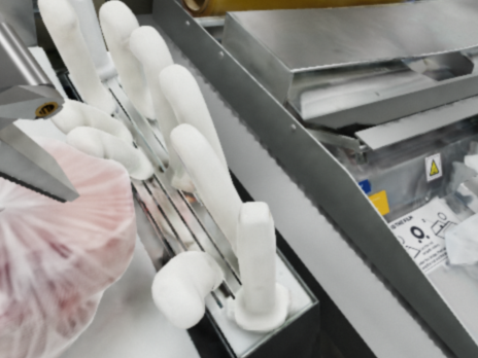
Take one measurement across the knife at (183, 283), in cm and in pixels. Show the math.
Physical size: about 3.0 cm
Endpoints: (165, 265), (204, 304)
Size in pixels = sqrt((204 - 165)^2 + (304 - 265)^2) = 55 px
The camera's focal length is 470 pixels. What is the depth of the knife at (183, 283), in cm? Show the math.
Distance = focal length * physical size / size in pixels = 470 * 3.0 / 55 = 25.6 cm
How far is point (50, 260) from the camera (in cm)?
25.1
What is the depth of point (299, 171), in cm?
43.4
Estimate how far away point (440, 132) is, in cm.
49.8
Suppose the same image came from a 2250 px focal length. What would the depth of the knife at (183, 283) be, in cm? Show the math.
Distance = focal length * physical size / size in pixels = 2250 * 3.0 / 55 = 122.7 cm
